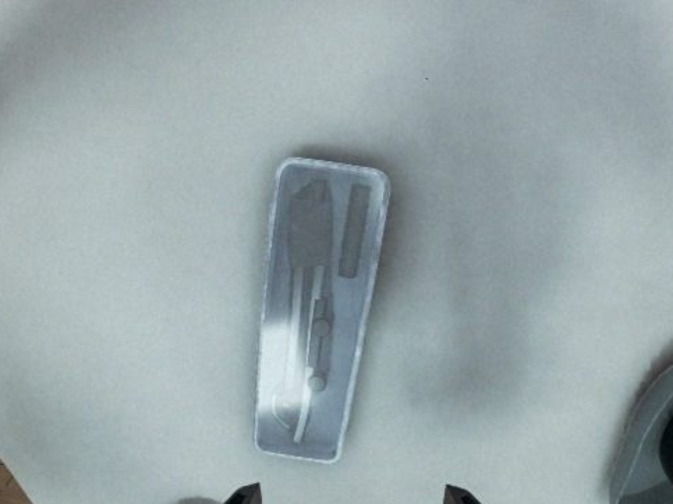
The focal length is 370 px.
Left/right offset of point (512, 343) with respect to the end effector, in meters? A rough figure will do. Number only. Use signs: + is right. 0.07
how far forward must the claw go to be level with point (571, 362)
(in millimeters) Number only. 40
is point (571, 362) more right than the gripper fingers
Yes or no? yes
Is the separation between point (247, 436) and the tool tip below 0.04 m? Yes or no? no
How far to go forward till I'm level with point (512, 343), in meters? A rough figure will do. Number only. 0.04
